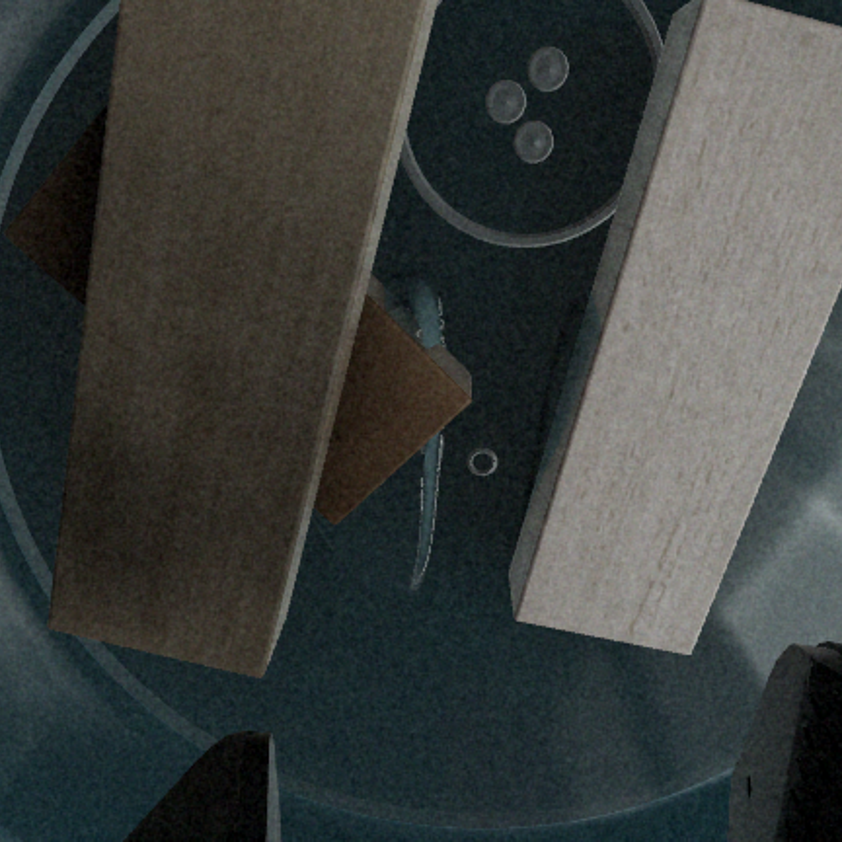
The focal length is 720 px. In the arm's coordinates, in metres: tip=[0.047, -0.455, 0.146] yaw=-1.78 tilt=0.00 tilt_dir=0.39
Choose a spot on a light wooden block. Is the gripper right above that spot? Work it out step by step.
Light wooden block: at (151, 538)
Where the gripper would land: (487, 544)
Error right in the picture: about -0.045 m
Error up in the picture: about 0.017 m
Picture right, in the arm's axes = (cos(yaw), sin(yaw)) = (cos(-1.78), sin(-1.78)) = (-0.208, -0.978)
Picture up, in the arm's axes = (-sin(yaw), cos(yaw)) = (0.978, -0.208)
Move = error right * picture right + error up * picture up = -0.045 * (-0.208, -0.978) + 0.017 * (0.978, -0.208) = (0.026, 0.040) m
Goal = tip + move = (0.047, -0.455) + (0.026, 0.040) = (0.073, -0.415) m
Distance to move = sqrt(0.026^2 + 0.040^2) = 0.048 m
Lined up (within 0.02 m)? 0.048 >= 0.02, so no
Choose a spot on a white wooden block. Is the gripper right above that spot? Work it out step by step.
White wooden block: at (782, 174)
Where the gripper would land: (487, 544)
Error right in the picture: about 0.036 m
Error up in the picture: about 0.061 m
Picture right, in the arm's axes = (cos(yaw), sin(yaw)) = (cos(-1.78), sin(-1.78)) = (-0.208, -0.978)
Picture up, in the arm's axes = (-sin(yaw), cos(yaw)) = (0.978, -0.208)
Move = error right * picture right + error up * picture up = 0.036 * (-0.208, -0.978) + 0.061 * (0.978, -0.208) = (0.052, -0.048) m
Goal = tip + move = (0.047, -0.455) + (0.052, -0.048) = (0.099, -0.503) m
Distance to move = sqrt(0.052^2 + (-0.048)^2) = 0.071 m
Lined up (within 0.02 m)? 0.071 >= 0.02, so no
